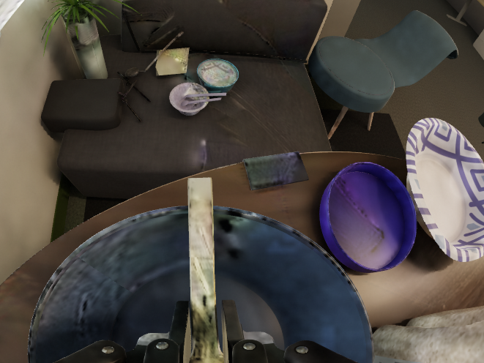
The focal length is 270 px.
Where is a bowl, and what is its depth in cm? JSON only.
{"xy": [224, 69], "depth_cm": 111.2}
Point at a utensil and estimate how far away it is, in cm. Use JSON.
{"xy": [198, 268], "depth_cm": 12.1}
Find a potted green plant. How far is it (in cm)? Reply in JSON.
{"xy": [88, 51], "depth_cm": 96.9}
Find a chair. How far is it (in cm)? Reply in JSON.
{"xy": [411, 42], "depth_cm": 128.5}
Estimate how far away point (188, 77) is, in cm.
118.4
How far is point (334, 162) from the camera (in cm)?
22.2
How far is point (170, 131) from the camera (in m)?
1.03
